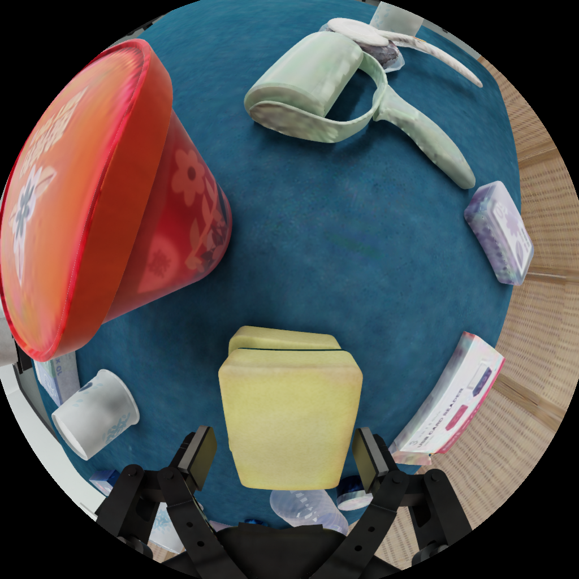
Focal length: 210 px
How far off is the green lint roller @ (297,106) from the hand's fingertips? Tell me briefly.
About 20.6 centimeters.

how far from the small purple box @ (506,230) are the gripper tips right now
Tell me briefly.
The gap is 23.7 centimeters.

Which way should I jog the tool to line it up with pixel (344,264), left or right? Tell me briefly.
The answer is right.

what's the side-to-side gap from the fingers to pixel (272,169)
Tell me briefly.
0.9 centimeters left to line up with pixel (272,169).

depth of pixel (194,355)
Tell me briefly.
I'd estimate 15.0 centimeters.

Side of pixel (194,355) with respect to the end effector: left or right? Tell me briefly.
That's left.

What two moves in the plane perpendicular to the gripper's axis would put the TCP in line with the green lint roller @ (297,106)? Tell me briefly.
Move 0.9 centimeters right and 20.6 centimeters up.

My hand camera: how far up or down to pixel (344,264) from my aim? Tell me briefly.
10.3 centimeters up relative to the gripper axis.

